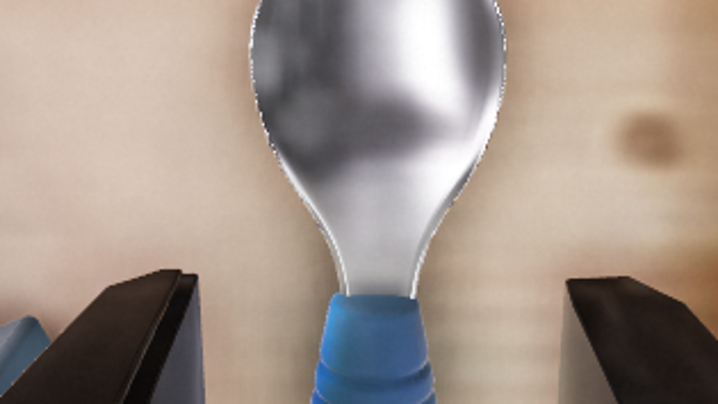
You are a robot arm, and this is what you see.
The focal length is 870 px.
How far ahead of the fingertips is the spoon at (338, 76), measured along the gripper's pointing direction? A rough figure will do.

roughly 1 cm

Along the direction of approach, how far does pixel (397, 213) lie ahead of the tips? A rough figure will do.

roughly 1 cm

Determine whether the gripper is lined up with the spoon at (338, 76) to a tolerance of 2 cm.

no

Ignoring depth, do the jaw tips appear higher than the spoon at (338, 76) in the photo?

no

